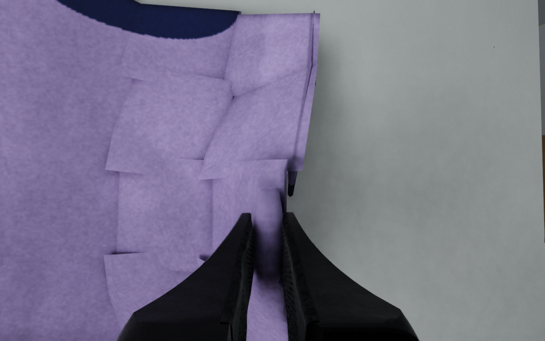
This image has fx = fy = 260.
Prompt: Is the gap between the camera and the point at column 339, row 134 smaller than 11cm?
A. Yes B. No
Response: B.

